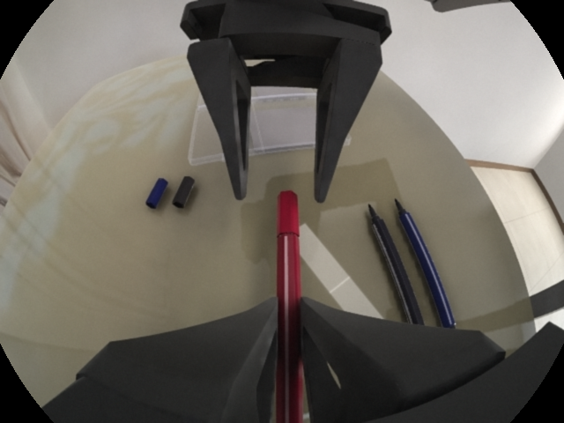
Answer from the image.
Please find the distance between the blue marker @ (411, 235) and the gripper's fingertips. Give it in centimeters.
Around 11.4 centimeters
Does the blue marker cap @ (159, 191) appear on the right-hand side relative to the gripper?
No
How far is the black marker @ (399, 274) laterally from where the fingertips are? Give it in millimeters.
Right by 76 millimeters
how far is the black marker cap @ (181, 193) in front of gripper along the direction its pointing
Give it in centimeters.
Around 7.4 centimeters
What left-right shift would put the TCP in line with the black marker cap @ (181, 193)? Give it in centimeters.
Left by 8.2 centimeters
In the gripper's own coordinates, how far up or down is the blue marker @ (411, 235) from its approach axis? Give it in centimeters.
Up by 1.9 centimeters
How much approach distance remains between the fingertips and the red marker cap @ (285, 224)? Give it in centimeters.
Around 2.1 centimeters
